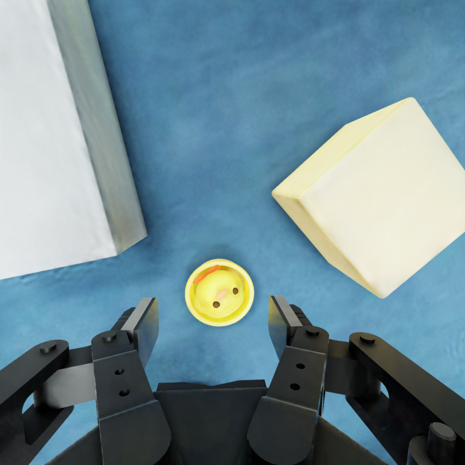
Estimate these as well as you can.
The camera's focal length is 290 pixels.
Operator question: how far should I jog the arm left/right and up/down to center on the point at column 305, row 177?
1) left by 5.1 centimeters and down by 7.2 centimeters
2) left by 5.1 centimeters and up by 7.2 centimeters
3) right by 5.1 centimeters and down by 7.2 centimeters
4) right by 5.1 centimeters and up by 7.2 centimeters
4) right by 5.1 centimeters and up by 7.2 centimeters
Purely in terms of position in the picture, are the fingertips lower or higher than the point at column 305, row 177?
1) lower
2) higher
1) lower
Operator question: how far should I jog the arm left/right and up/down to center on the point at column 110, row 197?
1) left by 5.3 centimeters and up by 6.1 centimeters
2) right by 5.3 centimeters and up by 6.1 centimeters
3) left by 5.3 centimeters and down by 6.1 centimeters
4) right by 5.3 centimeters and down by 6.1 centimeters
1) left by 5.3 centimeters and up by 6.1 centimeters
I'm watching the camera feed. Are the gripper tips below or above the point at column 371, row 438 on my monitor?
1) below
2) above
2) above
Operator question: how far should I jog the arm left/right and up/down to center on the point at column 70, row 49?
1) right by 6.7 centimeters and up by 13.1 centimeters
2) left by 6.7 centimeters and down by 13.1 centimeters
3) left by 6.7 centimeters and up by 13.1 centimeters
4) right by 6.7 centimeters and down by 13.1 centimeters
3) left by 6.7 centimeters and up by 13.1 centimeters
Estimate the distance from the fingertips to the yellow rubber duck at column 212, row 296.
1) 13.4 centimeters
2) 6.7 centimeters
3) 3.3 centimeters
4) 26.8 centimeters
3) 3.3 centimeters
